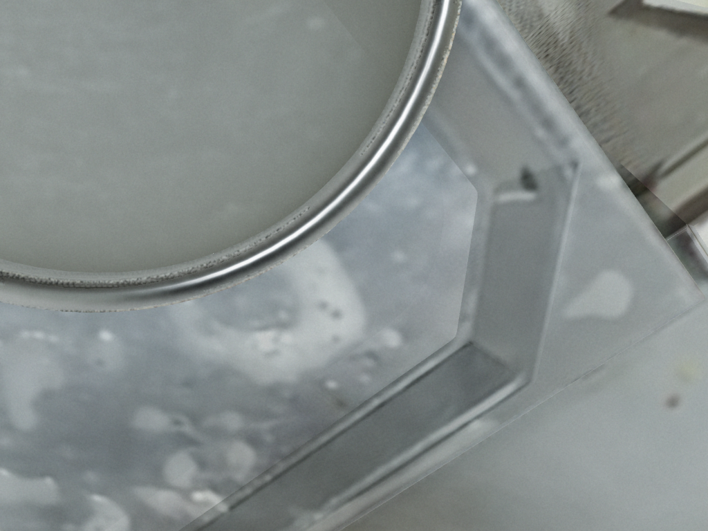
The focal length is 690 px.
Query: What depth does the camera see point (497,101) at? [cm]
Result: 19.4
Query: Tell which is farther away: point (204,284) or point (609,167).
Result: point (609,167)
Query: Could you estimate how far point (557,94) is from the camera? [cm]
Result: 18.9
Query: How far back from the lens is point (488,431)? [cm]
Result: 23.6
Query: Compute the norm of the vector from point (46,303) to point (557,94). [cm]
Result: 14.0
Query: Let me know the depth of point (479,32). [cm]
Result: 18.4
Query: From this vantage point, how far off is point (46,303)? [cm]
Result: 14.4
Query: I'm wondering how far point (609,167) is from point (479,32). [cm]
Result: 5.4
